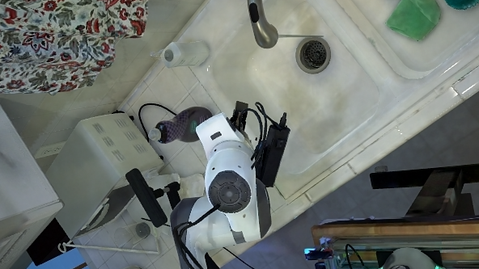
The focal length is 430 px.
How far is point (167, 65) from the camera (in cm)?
118.1
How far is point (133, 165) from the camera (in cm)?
131.1
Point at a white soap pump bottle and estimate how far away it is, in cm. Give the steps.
Location: (177, 52)
Endpoints: (179, 42), (181, 66)
Apparent span = sqrt((181 - 179)**2 + (66 - 42)**2) = 24 px
Real span ~ 6.8 cm
Distance from the camera = focal length * real span / apparent span = 430 * 6.8 / 24 = 121.8 cm
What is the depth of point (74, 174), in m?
1.348
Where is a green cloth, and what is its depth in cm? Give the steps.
Location: (417, 15)
Endpoints: (401, 0), (436, 25)
Apparent span = sqrt((436 - 401)**2 + (25 - 0)**2) = 43 px
Real span ~ 11.3 cm
Distance from the camera = focal length * real span / apparent span = 430 * 11.3 / 43 = 113.0 cm
